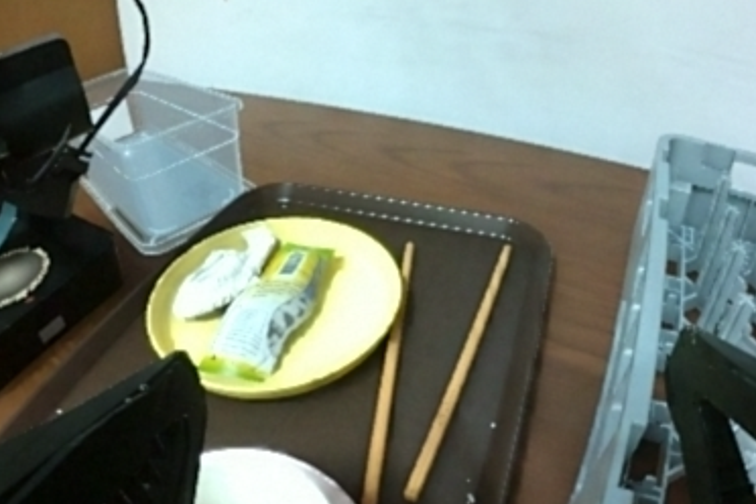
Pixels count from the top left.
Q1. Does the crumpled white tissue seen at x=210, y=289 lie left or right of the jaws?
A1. left

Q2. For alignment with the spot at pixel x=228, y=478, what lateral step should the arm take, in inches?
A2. left: 3.1 in

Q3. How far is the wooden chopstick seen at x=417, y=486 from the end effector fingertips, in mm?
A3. about 181 mm

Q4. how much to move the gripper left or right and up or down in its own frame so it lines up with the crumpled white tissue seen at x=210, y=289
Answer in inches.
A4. left: 6.3 in / down: 5.5 in

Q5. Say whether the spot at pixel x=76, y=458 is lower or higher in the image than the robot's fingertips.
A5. lower

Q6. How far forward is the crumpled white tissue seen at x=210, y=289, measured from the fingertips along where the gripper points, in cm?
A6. about 21.9 cm

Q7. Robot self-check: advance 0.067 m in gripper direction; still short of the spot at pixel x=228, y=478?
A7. no

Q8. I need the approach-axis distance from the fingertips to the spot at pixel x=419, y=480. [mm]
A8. about 82 mm

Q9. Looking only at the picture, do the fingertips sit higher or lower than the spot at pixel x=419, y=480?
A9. higher

